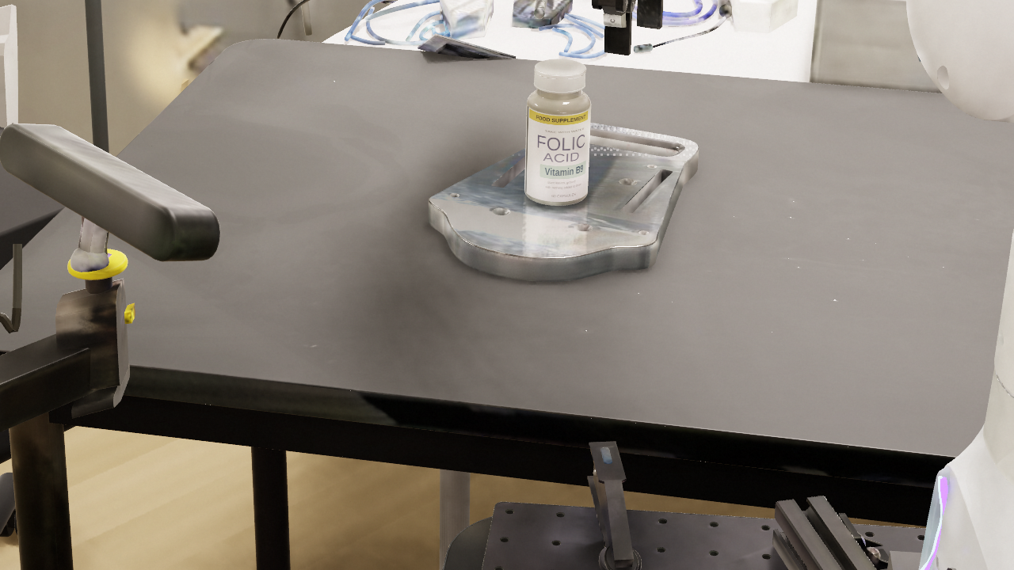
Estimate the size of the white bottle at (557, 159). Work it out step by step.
Real size: about 9.0 cm
Edges: (556, 205), (559, 93)
Size in the image = sqrt((559 - 556)^2 + (205 - 93)^2) = 112 px
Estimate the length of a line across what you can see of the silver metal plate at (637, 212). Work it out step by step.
Real size: about 21.1 cm
Edges: (430, 225), (683, 185)
Size in the image = sqrt((683 - 430)^2 + (225 - 185)^2) = 256 px
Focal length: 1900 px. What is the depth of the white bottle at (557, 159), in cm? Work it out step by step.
Distance = focal length * real size / size in the image = 1900 * 9.0 / 112 = 152.7 cm
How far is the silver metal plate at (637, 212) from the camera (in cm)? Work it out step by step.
Distance = focal length * real size / size in the image = 1900 * 21.1 / 256 = 156.6 cm
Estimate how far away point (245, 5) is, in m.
2.920
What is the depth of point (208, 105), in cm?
174.2
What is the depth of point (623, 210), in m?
1.502
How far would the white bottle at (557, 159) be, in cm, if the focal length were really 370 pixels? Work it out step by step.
Distance = focal length * real size / size in the image = 370 * 9.0 / 112 = 29.7 cm
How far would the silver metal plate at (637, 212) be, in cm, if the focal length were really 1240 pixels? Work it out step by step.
Distance = focal length * real size / size in the image = 1240 * 21.1 / 256 = 102.2 cm
